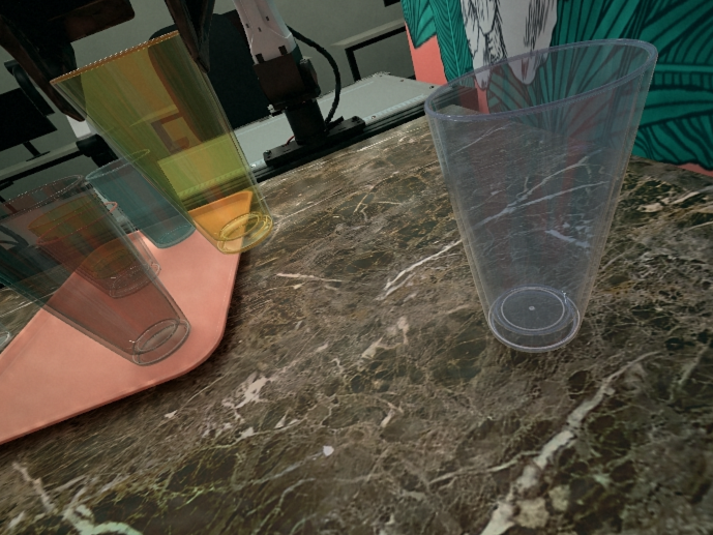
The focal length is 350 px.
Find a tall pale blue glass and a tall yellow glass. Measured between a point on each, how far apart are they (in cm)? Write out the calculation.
Tall pale blue glass: pixel (508, 120), depth ~ 11.1 cm
Tall yellow glass: pixel (190, 146), depth ~ 22.2 cm
Gap in the image plane ~ 17.1 cm
Depth gap = 22.2 - 11.1 = 11.1 cm
Distance = sqrt(gap in the image plane**2 + depth gap**2) = sqrt(17.1**2 + 11.1**2) = 20.4 cm
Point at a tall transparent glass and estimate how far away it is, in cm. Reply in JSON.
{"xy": [71, 281], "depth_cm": 22.8}
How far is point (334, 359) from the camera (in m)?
0.247
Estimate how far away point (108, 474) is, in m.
0.227
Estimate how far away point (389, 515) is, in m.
0.163
